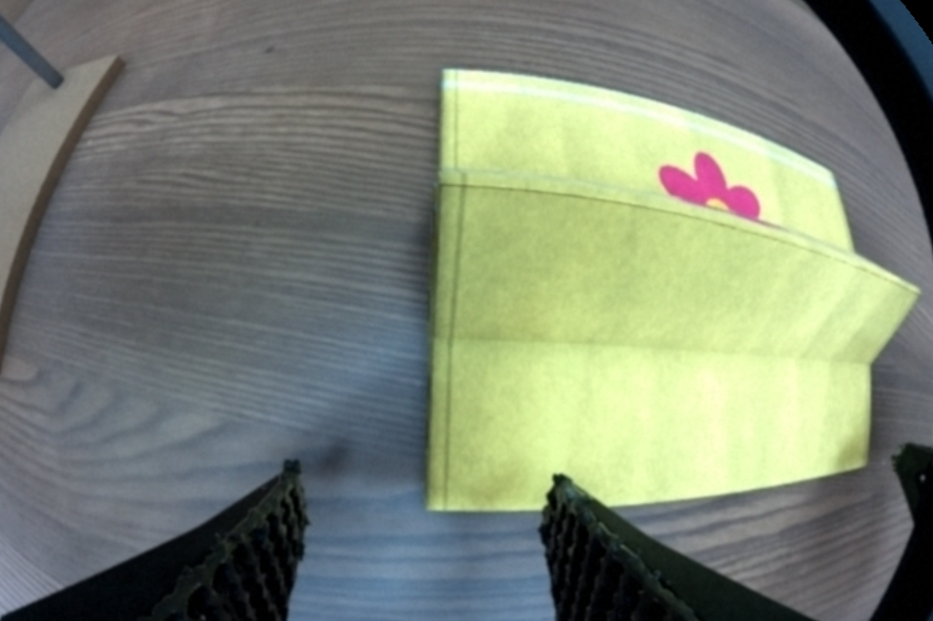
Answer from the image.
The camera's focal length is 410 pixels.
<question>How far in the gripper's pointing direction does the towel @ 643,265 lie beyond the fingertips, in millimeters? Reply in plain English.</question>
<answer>In the pointing direction, the distance still to close between the jaws and the towel @ 643,265 is 47 millimeters.</answer>
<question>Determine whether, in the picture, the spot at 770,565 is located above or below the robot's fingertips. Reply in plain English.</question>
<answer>In the picture, the spot at 770,565 is below the robot's fingertips.</answer>
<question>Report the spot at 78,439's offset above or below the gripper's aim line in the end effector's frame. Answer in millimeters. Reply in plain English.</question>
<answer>The up/down move of the end effector in its own frame that lines it up with the spot at 78,439 is 22 millimeters down.</answer>
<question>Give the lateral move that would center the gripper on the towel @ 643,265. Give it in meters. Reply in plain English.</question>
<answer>The side offset from the fingertips to the towel @ 643,265 works out to 0.070 meters right.</answer>
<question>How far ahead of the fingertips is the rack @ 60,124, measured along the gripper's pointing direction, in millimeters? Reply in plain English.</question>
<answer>Projected onto the approach axis, the distance from the fingertips to the rack @ 60,124 comes to 132 millimeters.</answer>
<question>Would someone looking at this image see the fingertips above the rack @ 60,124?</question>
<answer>No.</answer>
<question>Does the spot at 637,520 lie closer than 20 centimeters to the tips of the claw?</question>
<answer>Yes.</answer>
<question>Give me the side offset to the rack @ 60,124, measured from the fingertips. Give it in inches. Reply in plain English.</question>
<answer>Laterally, the rack @ 60,124 lies away from the gripper tips by 9.5 inches left.</answer>
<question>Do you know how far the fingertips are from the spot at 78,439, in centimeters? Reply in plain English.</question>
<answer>Straight-line range from the fingertips to the spot at 78,439: 18.1 centimeters.</answer>
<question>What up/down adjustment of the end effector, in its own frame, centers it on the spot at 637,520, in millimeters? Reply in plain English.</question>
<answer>The up/down offset of the spot at 637,520 from the tool axis, in the end effector's frame, is 49 millimeters down.</answer>
